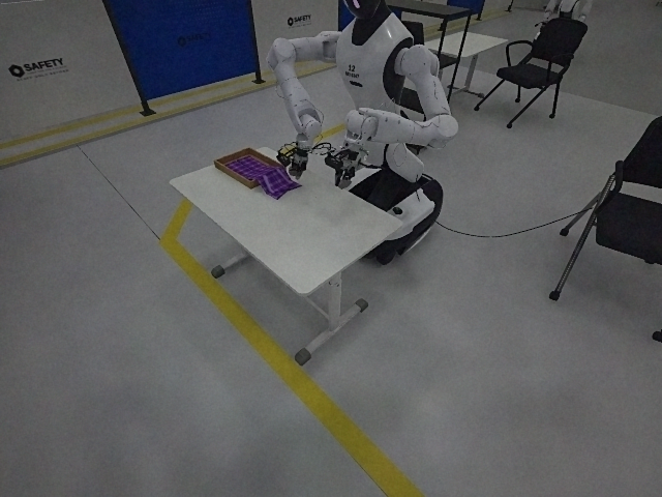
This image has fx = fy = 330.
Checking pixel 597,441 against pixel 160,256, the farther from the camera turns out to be pixel 160,256.
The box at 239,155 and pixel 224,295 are 0.80 m apart.
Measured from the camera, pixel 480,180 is 2.79 m away.
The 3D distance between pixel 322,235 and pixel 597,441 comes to 1.45 m.
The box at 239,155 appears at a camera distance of 1.79 m.
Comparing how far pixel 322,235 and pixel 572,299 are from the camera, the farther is pixel 572,299.
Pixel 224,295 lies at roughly 1.91 m from the camera.
